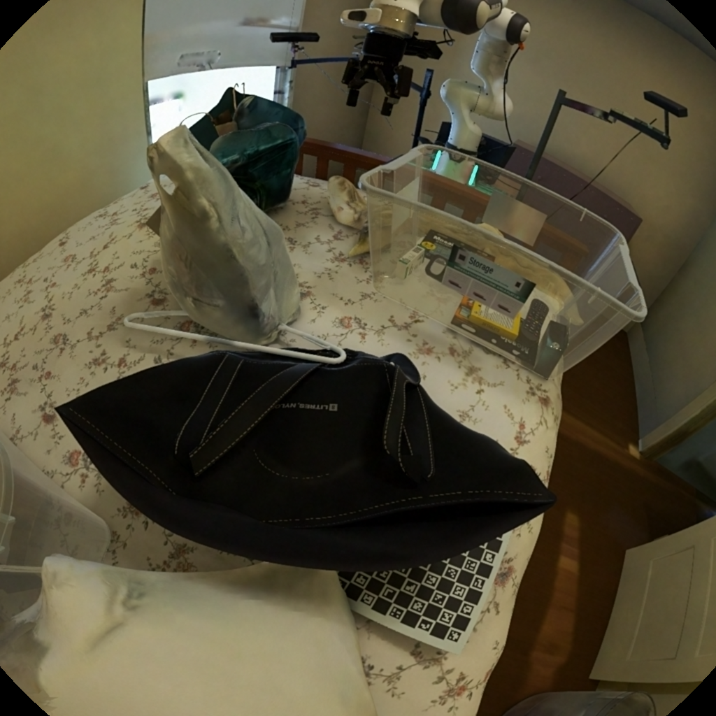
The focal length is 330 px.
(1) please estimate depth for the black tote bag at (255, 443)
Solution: 33.1 cm
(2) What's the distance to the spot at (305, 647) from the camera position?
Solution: 20.7 cm
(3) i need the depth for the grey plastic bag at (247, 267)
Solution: 44.5 cm
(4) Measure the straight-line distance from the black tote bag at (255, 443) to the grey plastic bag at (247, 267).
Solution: 25.7 cm
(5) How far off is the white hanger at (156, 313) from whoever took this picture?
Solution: 53.8 cm
